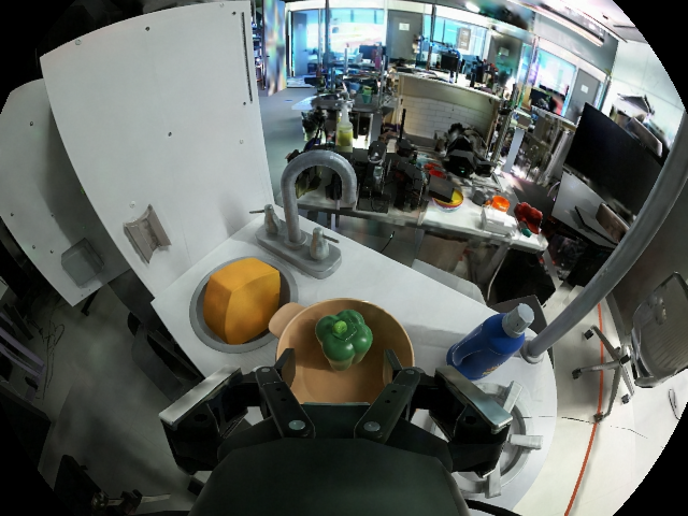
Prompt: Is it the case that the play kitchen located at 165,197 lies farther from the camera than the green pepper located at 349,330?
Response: yes

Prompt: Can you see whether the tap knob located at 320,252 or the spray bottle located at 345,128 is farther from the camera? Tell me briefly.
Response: The spray bottle is more distant.

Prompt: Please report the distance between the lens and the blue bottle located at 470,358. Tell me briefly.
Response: 22.5 cm or so.

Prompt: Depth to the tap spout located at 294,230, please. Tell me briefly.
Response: 36.7 cm from the camera.

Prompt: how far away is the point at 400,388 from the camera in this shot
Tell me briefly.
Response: It's roughly 10.1 cm from the lens.

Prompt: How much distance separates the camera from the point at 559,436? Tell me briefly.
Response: I'd estimate 78.2 cm.

